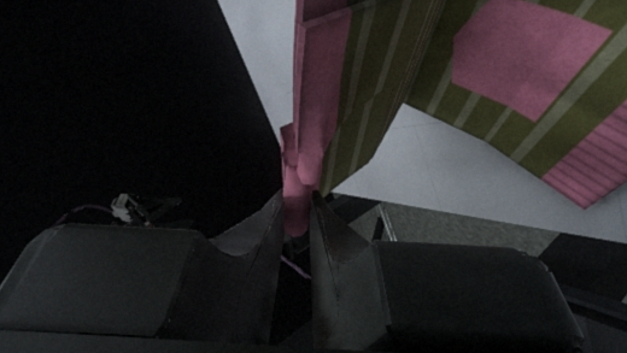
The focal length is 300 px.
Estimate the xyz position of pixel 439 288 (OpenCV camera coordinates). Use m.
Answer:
(0.013, 0.011, 0.031)

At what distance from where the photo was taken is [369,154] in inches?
8.51

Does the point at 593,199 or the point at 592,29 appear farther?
the point at 593,199

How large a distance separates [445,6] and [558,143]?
12.3 cm

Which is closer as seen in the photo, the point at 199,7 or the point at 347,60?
the point at 347,60

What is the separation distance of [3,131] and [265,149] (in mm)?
943

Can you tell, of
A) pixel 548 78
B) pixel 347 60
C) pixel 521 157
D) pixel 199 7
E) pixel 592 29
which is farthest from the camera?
pixel 199 7

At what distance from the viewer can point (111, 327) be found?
0.093 ft

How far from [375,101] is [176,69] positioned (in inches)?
50.36

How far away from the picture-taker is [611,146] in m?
0.19

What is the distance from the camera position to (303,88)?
0.11 m

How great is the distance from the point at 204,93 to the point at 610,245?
130.6 centimetres

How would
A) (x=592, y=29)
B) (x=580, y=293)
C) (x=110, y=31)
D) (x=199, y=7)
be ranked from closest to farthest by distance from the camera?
(x=592, y=29)
(x=580, y=293)
(x=110, y=31)
(x=199, y=7)

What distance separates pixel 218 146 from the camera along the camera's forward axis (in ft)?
4.34

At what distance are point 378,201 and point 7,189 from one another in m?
1.23

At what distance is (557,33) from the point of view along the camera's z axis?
18.1cm

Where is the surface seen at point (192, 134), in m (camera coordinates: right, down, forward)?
(-0.534, -0.187, 1.280)

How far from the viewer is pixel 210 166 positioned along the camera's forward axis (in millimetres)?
1304

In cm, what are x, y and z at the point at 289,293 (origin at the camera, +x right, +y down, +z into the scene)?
(-12.4, 59.5, 154.7)

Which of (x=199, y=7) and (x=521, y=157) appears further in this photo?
(x=199, y=7)

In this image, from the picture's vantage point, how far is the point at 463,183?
0.997 ft

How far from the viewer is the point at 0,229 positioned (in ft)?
3.17

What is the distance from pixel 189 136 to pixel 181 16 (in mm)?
514
